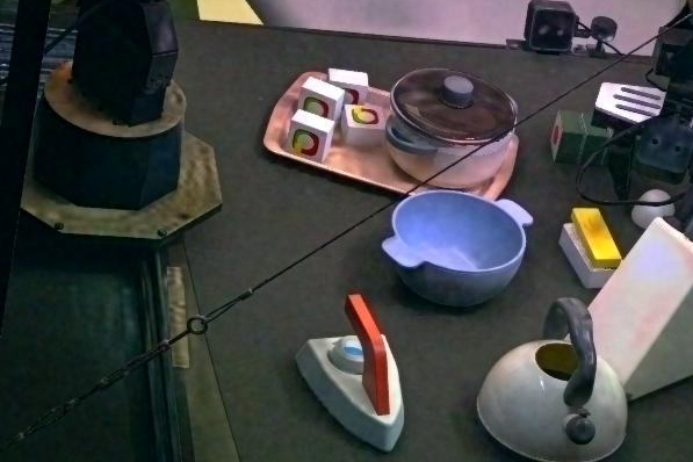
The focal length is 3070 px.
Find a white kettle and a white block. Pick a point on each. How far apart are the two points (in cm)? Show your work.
White kettle: pixel (546, 414), depth: about 250.6 cm
White block: pixel (365, 125), depth: about 285.6 cm
Difference in the image plane: about 28.3 cm
Depth difference = 285.6 - 250.6 = 35.0 cm
Distance = sqrt(difference in the image plane^2 + depth difference^2) = sqrt(28.3^2 + 35.0^2) = 45.0 cm
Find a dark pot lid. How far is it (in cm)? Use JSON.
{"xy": [442, 118], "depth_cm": 280.5}
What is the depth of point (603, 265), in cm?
274.1
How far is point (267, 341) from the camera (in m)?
2.601
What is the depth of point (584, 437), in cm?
248.0
